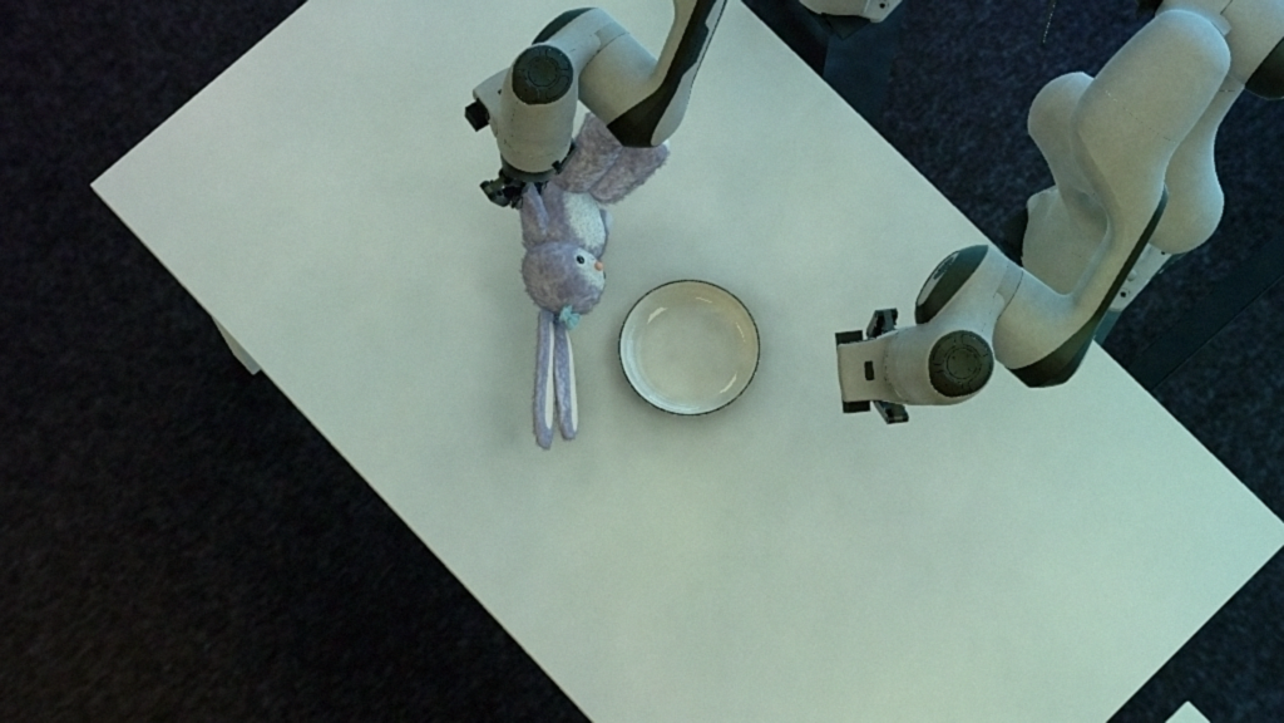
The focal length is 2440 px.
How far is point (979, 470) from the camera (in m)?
3.09
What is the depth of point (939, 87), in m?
4.04
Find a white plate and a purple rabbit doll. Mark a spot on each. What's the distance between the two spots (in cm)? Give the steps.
White plate: at (694, 342), depth ≈ 313.4 cm
Purple rabbit doll: at (556, 279), depth ≈ 301.4 cm
Gap in the image plane ≈ 18.9 cm
Depth gap = 313.4 − 301.4 = 12.0 cm
Distance = √(gap in the image plane² + depth gap²) = √(18.9² + 12.0²) = 22.4 cm
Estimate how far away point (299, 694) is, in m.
3.77
